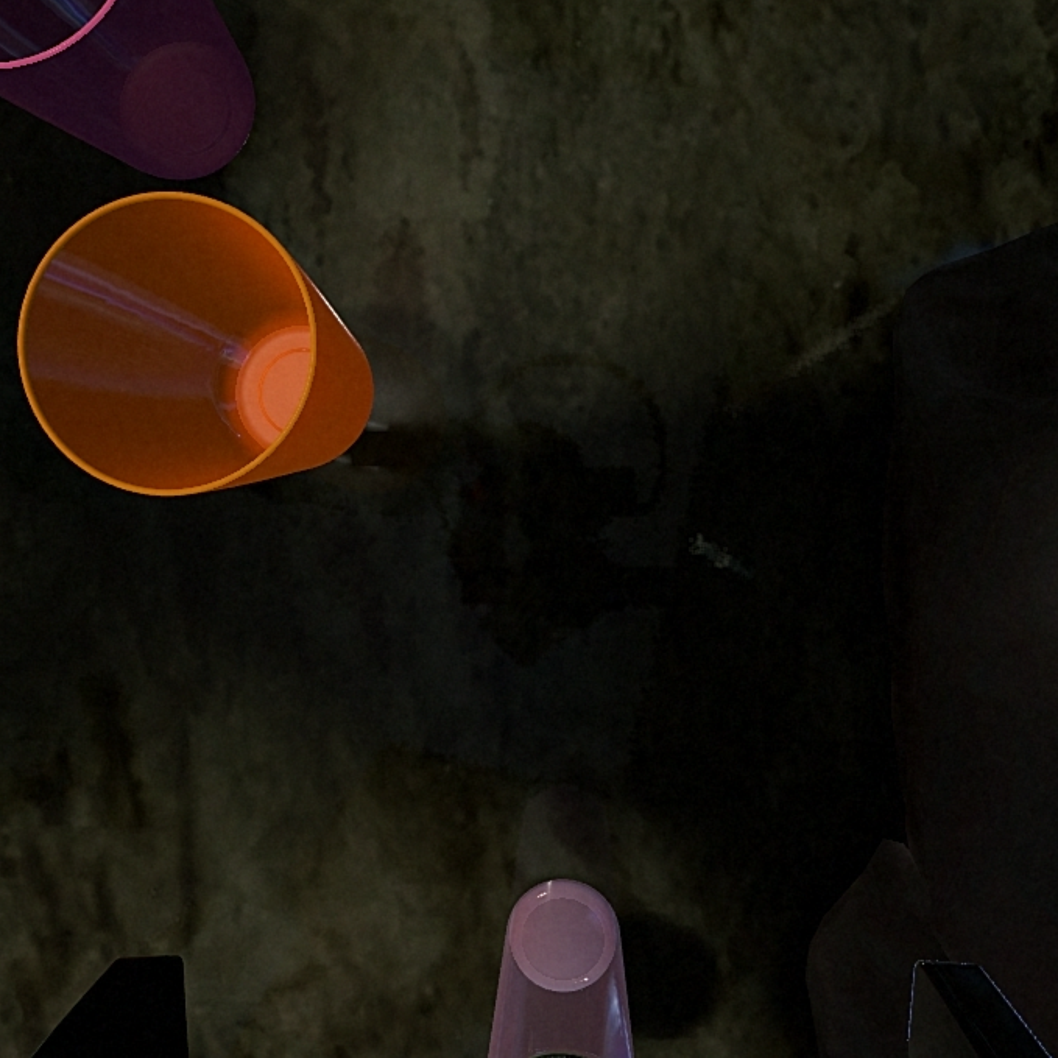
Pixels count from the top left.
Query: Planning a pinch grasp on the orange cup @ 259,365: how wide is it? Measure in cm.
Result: About 7.8 cm, judging by the image.
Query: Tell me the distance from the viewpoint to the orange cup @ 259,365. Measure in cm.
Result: Roughly 24.8 cm.
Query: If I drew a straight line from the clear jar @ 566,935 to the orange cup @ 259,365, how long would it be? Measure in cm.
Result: approx 22.9 cm
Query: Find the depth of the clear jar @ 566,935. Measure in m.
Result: The depth is 0.215 m.
